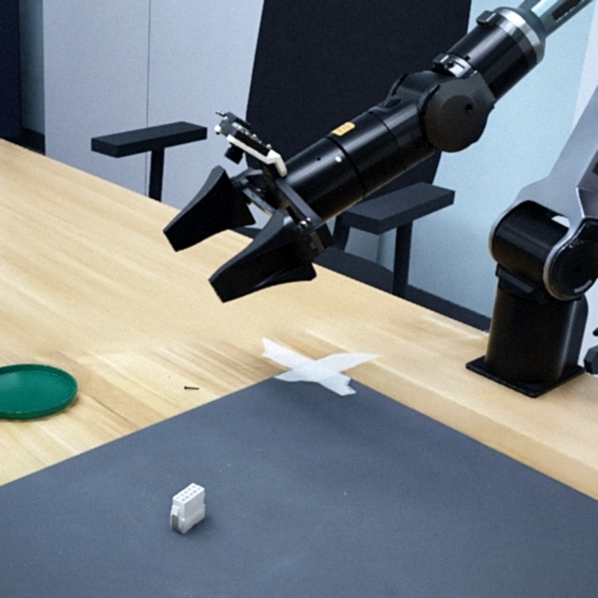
Measure how far the green lid near x=54, y=388 and the spot at x=552, y=204 are from each other. In m, please. Tell me briefly. -> The distance from the green lid near x=54, y=388 to the spot at x=552, y=204 is 0.46m.
Measure how far the spot at x=320, y=255 and the white terminal near x=182, y=511 are from each other. In m, please. Tell me briefly. -> The distance from the spot at x=320, y=255 to the white terminal near x=182, y=511 is 1.37m.
Measure how far the spot at x=239, y=484 and the spot at x=75, y=362 are from each other. In m, please. Tell me briefly. -> The distance from the spot at x=239, y=484 to the spot at x=75, y=362 is 0.24m.
Measure how far the spot at x=419, y=89 and the spot at x=101, y=182 are from each other. In m, please. Tell me briefly. -> The distance from the spot at x=419, y=89 to the spot at x=101, y=182 is 0.75m.
In this picture, how far from the camera is the white terminal near x=182, y=511 in m? Tell me briefly. -> In this image, the depth of the white terminal near x=182, y=511 is roughly 0.66m.
How far off is the green lid near x=54, y=388 from whoever took this picture in m? Tell me briefly. -> In this image, the depth of the green lid near x=54, y=388 is roughly 0.83m.
Depth of the spot at x=302, y=26 from the viewer in m? Tell me briefly. -> The spot at x=302, y=26 lies at roughly 1.98m from the camera.
